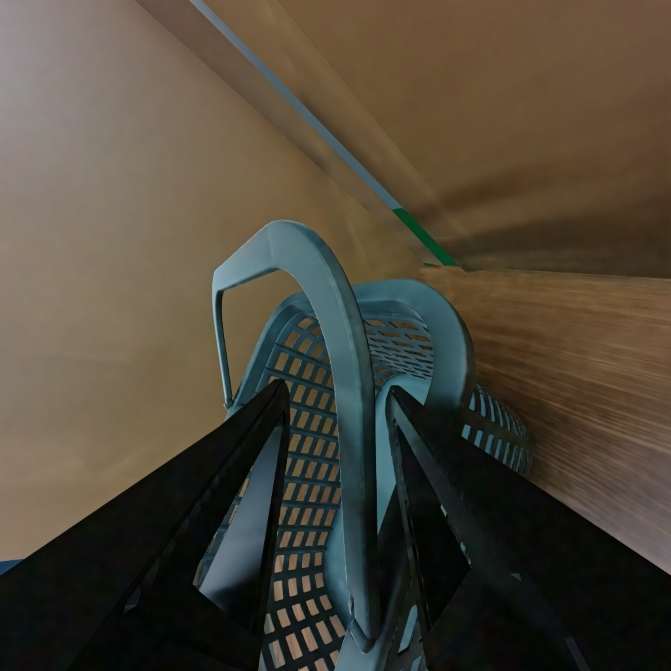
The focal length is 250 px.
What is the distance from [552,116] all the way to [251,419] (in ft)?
0.91

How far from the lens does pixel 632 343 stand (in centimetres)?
26.7

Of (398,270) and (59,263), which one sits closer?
(59,263)

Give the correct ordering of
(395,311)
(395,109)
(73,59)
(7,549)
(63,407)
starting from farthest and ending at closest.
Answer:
(7,549)
(63,407)
(73,59)
(395,109)
(395,311)

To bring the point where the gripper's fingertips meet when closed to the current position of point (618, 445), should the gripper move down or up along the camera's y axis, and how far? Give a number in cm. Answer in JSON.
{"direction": "down", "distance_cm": 8.6}

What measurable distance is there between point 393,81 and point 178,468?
11.84 inches

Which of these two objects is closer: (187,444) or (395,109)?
(395,109)

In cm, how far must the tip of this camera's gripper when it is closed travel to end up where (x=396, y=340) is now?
16.7

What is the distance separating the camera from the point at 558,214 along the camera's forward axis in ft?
0.84

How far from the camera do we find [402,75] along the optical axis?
0.20 m

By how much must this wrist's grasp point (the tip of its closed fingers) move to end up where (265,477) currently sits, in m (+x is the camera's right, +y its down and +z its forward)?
(-0.023, 0.020, -0.023)

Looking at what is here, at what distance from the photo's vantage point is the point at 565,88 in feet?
0.53

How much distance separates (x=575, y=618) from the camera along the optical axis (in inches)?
1.07

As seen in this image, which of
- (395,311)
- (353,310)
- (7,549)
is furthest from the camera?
(7,549)

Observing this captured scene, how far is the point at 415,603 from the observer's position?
0.14 meters

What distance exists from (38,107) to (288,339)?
394 mm

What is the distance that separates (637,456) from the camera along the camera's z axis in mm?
237

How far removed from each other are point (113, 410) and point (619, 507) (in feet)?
2.05

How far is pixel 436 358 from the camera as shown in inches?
5.11

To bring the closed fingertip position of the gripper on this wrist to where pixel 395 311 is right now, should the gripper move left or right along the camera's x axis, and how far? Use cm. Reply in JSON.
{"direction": "right", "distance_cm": 4.4}

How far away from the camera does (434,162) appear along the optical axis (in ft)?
0.89

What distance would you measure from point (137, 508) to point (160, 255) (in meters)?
0.40

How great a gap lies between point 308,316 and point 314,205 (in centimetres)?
20.8

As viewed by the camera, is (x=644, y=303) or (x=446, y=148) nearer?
(x=446, y=148)

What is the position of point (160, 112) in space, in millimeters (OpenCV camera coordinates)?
(-212, -270, 304)

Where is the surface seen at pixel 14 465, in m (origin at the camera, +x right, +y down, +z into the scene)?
(-0.450, 0.182, 0.351)

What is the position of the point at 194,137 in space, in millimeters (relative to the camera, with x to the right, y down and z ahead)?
(-182, -256, 325)
